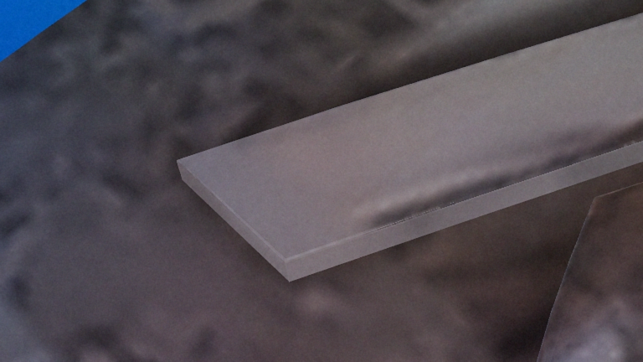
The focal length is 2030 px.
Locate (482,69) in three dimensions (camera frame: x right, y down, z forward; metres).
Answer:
(0.070, -0.048, 0.884)

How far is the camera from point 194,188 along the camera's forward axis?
2.887 feet

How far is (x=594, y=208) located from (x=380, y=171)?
0.303 ft

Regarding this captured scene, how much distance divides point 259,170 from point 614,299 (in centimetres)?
15.9

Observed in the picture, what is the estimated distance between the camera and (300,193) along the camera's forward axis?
0.86 m

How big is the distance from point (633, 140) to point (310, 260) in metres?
0.14

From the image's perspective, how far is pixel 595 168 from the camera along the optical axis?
0.86m

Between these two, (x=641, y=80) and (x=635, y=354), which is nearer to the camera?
(x=635, y=354)

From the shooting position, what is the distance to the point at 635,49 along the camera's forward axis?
0.88m

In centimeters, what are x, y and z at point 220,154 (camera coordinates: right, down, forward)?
(-4.3, -1.1, 87.3)

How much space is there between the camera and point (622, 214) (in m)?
0.86

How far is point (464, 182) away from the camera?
851 millimetres

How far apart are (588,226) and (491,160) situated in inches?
1.96

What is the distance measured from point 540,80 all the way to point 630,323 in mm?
118

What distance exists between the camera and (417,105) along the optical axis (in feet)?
2.88

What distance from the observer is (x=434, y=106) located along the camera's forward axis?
2.872 ft

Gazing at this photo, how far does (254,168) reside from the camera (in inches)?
34.11

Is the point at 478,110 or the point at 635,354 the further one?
the point at 478,110

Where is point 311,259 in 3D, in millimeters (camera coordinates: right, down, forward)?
(-4, 32, 843)

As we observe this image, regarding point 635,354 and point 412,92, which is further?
point 412,92

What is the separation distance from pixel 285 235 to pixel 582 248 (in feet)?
0.41
